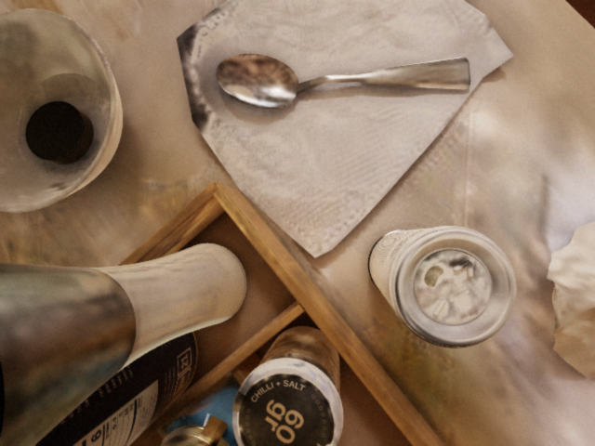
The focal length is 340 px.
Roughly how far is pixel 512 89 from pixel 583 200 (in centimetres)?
9.2

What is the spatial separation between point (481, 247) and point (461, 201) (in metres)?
0.119

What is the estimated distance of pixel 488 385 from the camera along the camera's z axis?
0.237 m

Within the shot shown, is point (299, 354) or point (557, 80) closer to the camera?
point (299, 354)

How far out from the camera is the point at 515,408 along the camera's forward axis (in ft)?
0.770

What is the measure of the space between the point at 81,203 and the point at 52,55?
118 mm

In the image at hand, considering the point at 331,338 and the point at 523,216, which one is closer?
the point at 331,338

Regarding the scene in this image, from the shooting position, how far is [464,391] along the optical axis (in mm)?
239

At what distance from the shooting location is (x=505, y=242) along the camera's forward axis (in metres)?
0.240

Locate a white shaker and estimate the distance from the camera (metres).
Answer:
[425,282], 0.143 metres

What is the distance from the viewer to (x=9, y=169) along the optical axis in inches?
10.51

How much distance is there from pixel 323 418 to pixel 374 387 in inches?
1.99

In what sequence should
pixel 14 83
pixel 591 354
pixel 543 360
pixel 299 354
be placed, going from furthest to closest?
1. pixel 14 83
2. pixel 543 360
3. pixel 591 354
4. pixel 299 354

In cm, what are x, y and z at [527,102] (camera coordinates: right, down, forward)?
(16.5, -8.6, 24.1)

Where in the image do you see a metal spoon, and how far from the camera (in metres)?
[243, 72], 0.255 metres

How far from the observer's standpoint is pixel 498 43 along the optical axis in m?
0.236

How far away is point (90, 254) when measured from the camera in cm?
28.1

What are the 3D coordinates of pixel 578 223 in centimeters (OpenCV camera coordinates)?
(19.6, 0.0, 23.4)

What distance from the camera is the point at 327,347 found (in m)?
0.217
